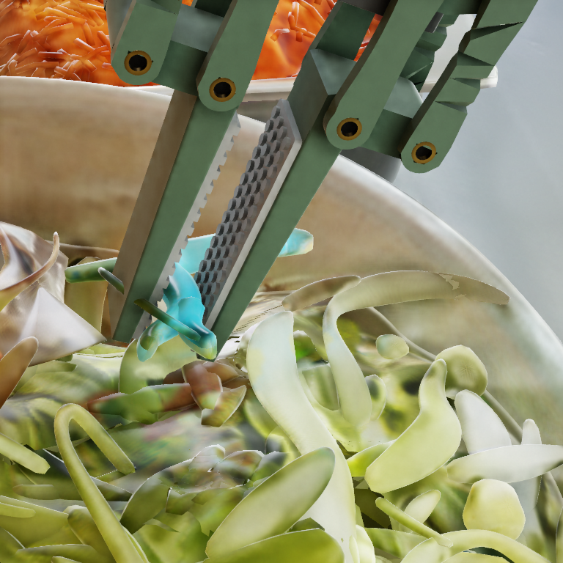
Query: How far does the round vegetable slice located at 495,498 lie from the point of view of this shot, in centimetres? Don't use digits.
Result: thirty-seven centimetres
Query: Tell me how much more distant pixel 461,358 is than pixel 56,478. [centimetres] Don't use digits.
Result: six centimetres
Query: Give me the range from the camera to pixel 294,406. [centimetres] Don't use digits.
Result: thirty-eight centimetres
